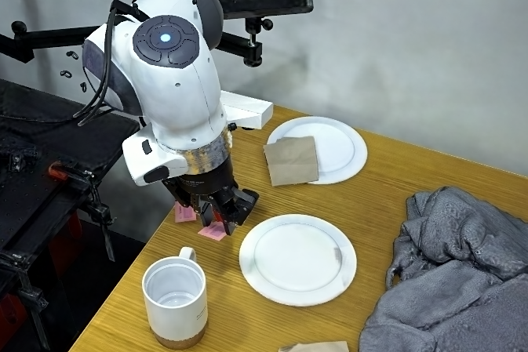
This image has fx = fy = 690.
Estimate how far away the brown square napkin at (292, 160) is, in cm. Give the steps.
Physical size ≈ 9.5 cm
Edge pixels: (266, 164), (316, 157)
Size in pixels = √((316 − 266)² + (164 − 157)²) = 50 px
Distance = focal length × physical size / size in pixels = 690 × 9.5 / 50 = 131.1 cm
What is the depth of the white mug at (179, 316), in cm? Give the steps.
Physical size ≈ 13.7 cm
Edge pixels: (168, 257), (186, 348)
Size in pixels = √((186 − 168)² + (348 − 257)²) = 93 px
Distance = focal length × physical size / size in pixels = 690 × 13.7 / 93 = 101.6 cm
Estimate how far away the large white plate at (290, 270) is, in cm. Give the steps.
Physical size ≈ 19.0 cm
Edge pixels: (239, 260), (356, 260)
Size in pixels = 356 − 239 = 117 px
Distance = focal length × physical size / size in pixels = 690 × 19.0 / 117 = 112.1 cm
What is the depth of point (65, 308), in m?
1.447
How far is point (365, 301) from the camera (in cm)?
105.9
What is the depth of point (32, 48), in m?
1.257
